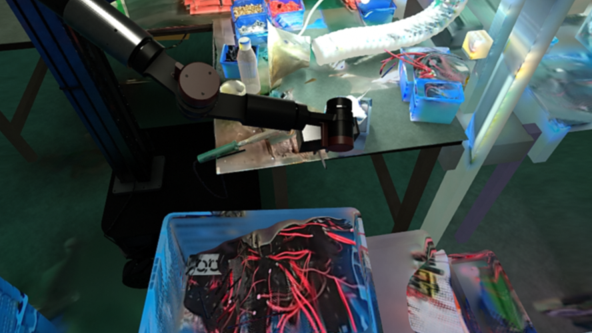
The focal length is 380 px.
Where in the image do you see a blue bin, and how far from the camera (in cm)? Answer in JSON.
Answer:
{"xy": [424, 98], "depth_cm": 105.8}

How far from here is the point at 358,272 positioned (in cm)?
103.7

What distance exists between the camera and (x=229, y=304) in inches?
45.40

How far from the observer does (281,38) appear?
3.804 feet

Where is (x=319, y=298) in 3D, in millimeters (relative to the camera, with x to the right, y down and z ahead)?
(61, 353, 1027)

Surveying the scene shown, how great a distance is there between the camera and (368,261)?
105.9 cm

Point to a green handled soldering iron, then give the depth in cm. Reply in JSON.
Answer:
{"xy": [219, 152], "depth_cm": 105.0}

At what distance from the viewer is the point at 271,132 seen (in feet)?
3.517

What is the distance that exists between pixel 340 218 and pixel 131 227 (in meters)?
0.777

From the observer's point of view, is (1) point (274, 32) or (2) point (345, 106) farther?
(1) point (274, 32)

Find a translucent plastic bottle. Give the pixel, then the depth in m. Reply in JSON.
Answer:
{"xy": [252, 71], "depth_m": 1.159}

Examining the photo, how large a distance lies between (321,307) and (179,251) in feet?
1.644

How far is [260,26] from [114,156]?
2.349 ft

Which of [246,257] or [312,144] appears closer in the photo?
[312,144]

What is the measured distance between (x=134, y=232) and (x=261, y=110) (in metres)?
0.953

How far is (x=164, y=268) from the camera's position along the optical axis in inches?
43.17

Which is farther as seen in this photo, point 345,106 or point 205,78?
point 345,106

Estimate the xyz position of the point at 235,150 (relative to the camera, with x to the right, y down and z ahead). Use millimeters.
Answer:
(-166, -45, 1060)

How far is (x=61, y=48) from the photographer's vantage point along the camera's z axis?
1.060m

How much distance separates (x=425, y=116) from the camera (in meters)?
1.117
